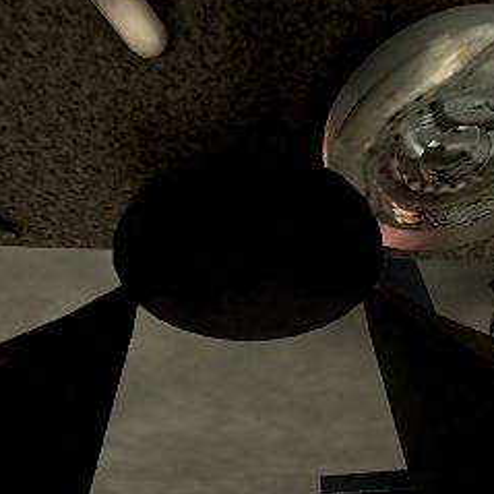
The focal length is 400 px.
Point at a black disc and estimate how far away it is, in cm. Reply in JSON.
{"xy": [224, 218], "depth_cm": 11.5}
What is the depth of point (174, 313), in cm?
15.0
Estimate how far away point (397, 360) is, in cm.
12.0
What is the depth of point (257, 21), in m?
0.138
